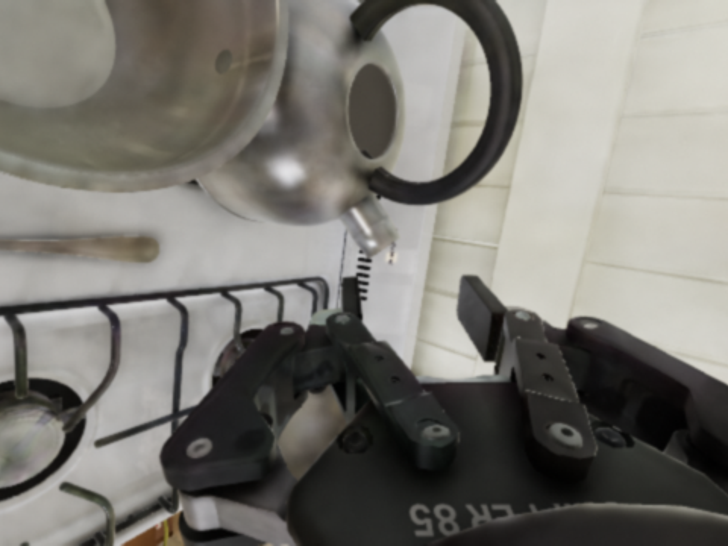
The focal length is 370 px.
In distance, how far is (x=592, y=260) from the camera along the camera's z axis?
1.545ft

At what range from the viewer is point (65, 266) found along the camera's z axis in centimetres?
26.5

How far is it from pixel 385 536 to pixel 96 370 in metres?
0.355

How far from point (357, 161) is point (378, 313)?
0.287m

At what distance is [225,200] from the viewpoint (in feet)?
1.020

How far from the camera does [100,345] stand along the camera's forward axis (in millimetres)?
316

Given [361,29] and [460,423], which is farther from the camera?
[361,29]

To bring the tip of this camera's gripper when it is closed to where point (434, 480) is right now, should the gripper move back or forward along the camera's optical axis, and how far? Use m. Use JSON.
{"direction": "back", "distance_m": 0.102}

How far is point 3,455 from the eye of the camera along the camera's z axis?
26.1cm

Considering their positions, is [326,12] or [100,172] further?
[326,12]

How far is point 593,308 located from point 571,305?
2.8 centimetres

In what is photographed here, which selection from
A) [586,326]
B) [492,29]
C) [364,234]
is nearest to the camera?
[586,326]

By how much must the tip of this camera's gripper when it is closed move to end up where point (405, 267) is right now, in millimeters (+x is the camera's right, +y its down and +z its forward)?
(35, -17, 334)

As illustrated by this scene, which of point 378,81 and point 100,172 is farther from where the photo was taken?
point 378,81

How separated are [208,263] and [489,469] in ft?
1.122

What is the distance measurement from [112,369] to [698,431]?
0.335 meters

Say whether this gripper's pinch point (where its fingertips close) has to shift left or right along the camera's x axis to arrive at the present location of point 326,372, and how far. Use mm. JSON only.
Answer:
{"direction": "left", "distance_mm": 32}

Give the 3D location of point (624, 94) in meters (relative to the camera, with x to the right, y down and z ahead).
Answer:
(0.282, -0.195, 0.430)

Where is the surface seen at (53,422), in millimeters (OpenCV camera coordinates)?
(-251, 121, 283)

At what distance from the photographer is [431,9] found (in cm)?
46.7

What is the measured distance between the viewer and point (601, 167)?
0.444 metres

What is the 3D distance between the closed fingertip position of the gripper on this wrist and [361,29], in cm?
19.5

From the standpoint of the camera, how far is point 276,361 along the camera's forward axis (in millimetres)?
103

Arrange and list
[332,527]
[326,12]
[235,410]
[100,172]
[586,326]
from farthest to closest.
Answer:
[326,12] → [100,172] → [586,326] → [235,410] → [332,527]

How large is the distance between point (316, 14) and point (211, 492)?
0.890ft

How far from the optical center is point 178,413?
33.8 cm

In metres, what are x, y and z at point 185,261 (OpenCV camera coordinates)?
(-0.170, -0.011, 0.342)
